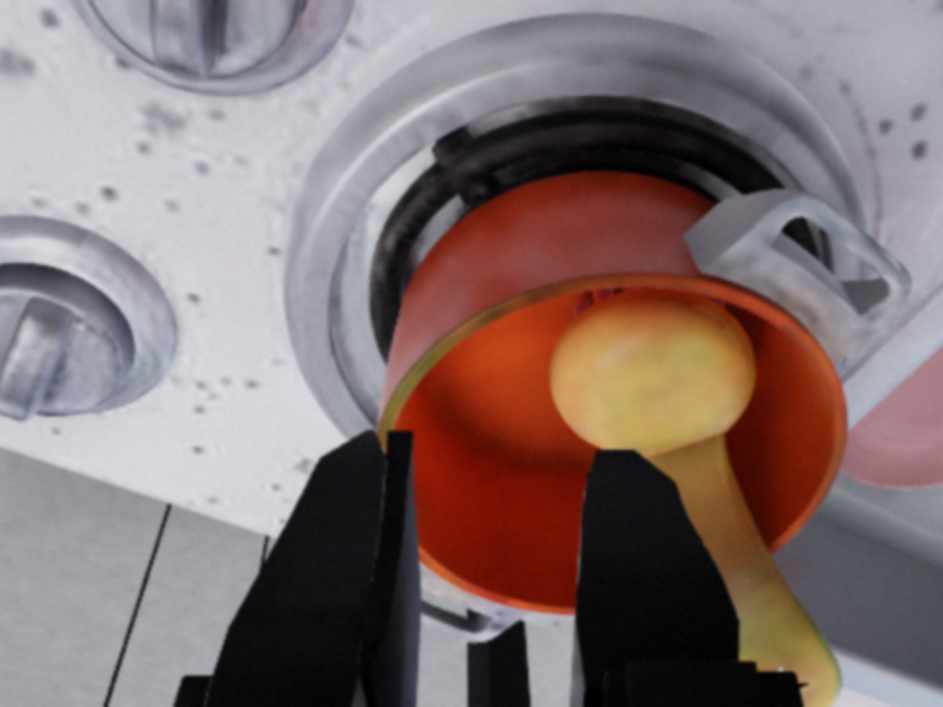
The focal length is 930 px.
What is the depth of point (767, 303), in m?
0.147
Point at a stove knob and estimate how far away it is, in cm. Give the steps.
Location: (46, 362)
Edge pixels: (0, 416), (72, 273)
Span in pixels = sqrt((72 - 0)**2 + (416 - 273)**2) = 160 px
True span ~ 3.6 cm
Distance = focal length * true span / span in pixels = 930 * 3.6 / 160 = 20.9 cm
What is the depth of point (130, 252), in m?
0.206
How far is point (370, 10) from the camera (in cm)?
17.7
